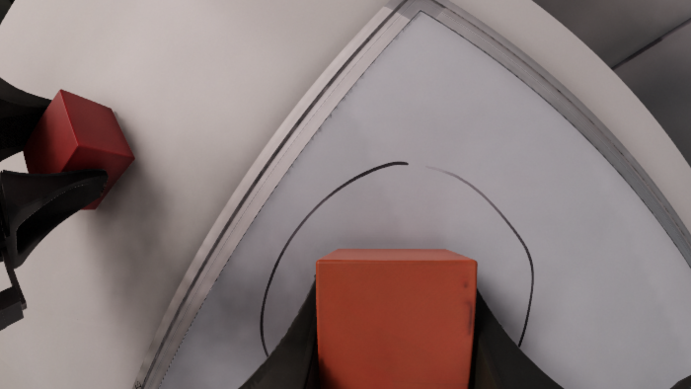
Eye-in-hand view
Where is the red cube at (76, 145) left-right relative to the gripper fingers, and how far? Answer in centimetres. Left by 15.7 cm.
How much more forward travel do the fingers need to be level with the red cube at (76, 145)? Answer in centimetres. 2.8 cm.
